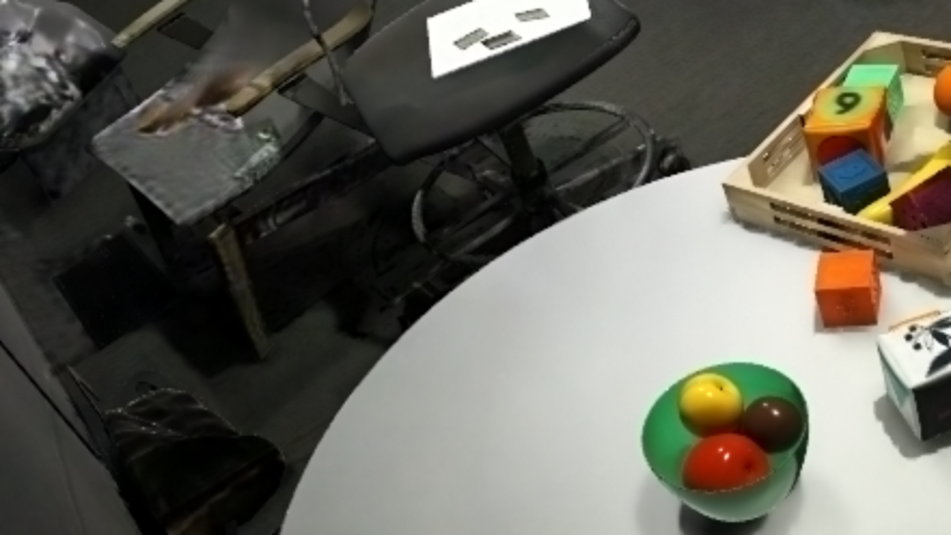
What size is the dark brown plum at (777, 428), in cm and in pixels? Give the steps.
True size ~ 5.0 cm
Edge pixels: (752, 403), (793, 444)
Size in the image = sqrt((793 - 752)**2 + (444 - 403)**2) = 58 px
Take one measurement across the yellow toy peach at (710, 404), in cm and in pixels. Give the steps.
True size ~ 5.8 cm
Edge pixels: (679, 412), (741, 397)
Size in the image = sqrt((741 - 679)**2 + (412 - 397)**2) = 64 px
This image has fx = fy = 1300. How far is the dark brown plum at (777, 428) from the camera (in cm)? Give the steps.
Distance from the camera = focal length * true size / size in the image = 1300 * 5.0 / 58 = 112.1 cm
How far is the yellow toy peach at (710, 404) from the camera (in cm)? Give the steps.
Distance from the camera = focal length * true size / size in the image = 1300 * 5.8 / 64 = 117.8 cm
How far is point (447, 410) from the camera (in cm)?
144.9
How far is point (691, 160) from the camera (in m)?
2.86
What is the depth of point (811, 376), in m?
1.28
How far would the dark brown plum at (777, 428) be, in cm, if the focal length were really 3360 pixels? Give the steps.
Distance from the camera = focal length * true size / size in the image = 3360 * 5.0 / 58 = 289.7 cm
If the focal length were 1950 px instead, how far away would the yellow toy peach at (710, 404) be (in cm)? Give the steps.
Distance from the camera = focal length * true size / size in the image = 1950 * 5.8 / 64 = 176.7 cm
